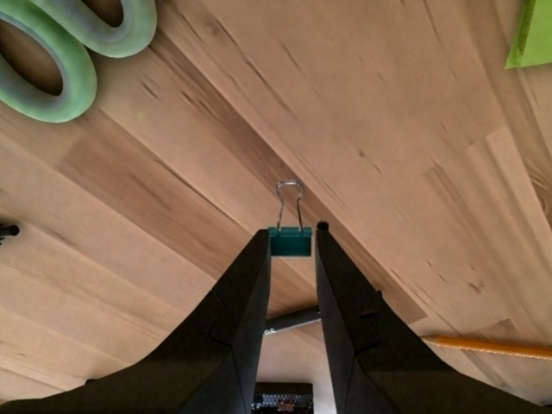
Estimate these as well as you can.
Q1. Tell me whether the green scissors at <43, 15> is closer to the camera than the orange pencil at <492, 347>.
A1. yes

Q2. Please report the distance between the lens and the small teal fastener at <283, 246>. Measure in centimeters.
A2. 10.6 centimeters or so.

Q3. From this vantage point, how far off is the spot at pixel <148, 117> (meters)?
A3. Maybe 0.135 meters.

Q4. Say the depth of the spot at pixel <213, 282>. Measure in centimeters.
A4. It's about 19.8 centimeters away.

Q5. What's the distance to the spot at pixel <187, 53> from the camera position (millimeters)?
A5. Somewhere near 119 millimeters.

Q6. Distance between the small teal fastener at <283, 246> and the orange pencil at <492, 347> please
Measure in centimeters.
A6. Roughly 22.1 centimeters.

